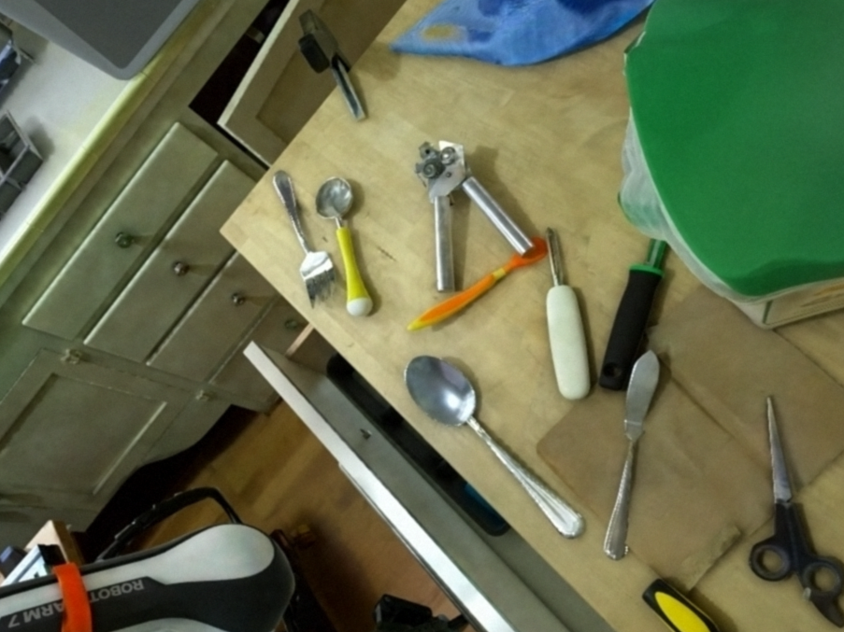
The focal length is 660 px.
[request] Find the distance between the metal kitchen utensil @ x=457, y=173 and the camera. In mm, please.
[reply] 695 mm
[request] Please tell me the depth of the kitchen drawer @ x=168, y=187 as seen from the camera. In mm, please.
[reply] 1224 mm
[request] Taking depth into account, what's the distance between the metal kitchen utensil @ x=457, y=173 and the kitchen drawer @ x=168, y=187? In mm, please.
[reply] 729 mm
